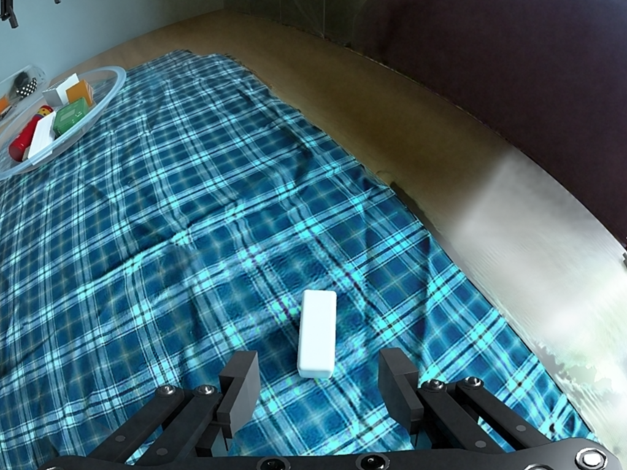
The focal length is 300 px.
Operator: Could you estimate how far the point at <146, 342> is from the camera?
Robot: 15cm.
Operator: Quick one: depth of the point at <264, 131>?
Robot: 25cm.
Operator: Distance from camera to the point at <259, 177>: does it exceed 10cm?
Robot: Yes.
